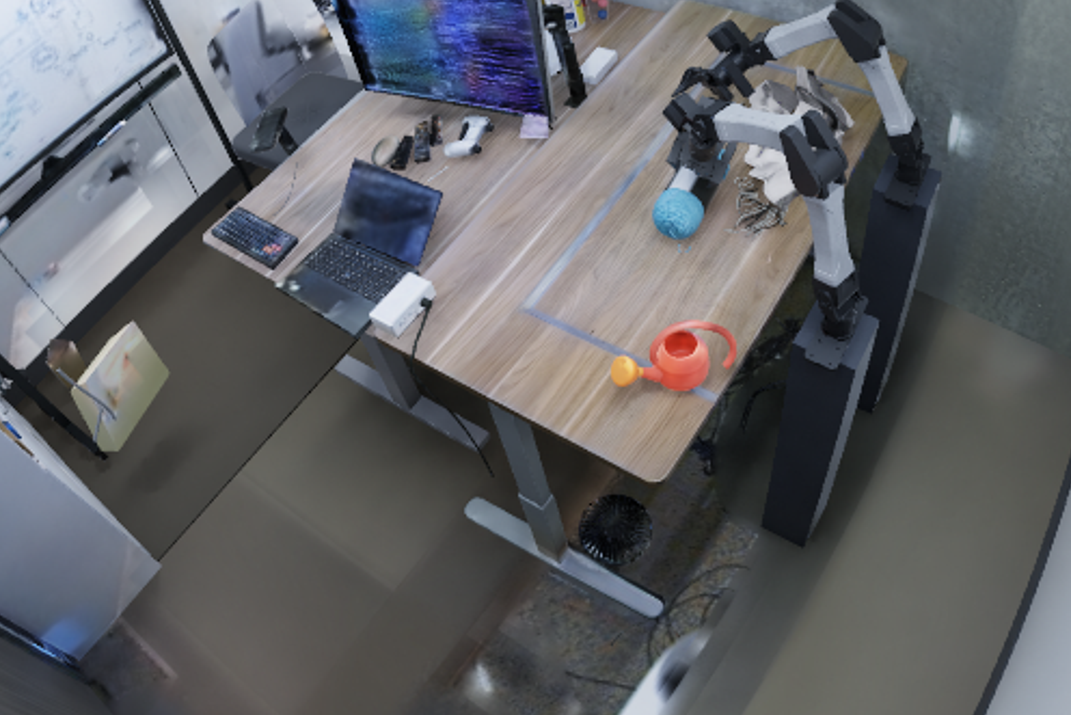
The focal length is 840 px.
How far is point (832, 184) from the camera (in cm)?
132.4
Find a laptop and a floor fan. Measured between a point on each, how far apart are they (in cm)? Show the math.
Laptop: pixel (335, 281), depth ≈ 206.8 cm
Floor fan: pixel (612, 519), depth ≈ 225.9 cm
Gap in the image plane ≈ 98.0 cm
Depth gap = 225.9 − 206.8 = 19.1 cm
Straight-line distance = √(gap in the image plane² + depth gap²) = √(98.0² + 19.1²) = 99.8 cm
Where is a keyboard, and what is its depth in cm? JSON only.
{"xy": [255, 236], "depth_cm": 225.4}
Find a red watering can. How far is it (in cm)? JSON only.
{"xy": [672, 363], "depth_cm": 151.1}
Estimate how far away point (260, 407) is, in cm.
297.4
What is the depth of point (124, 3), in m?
2.619
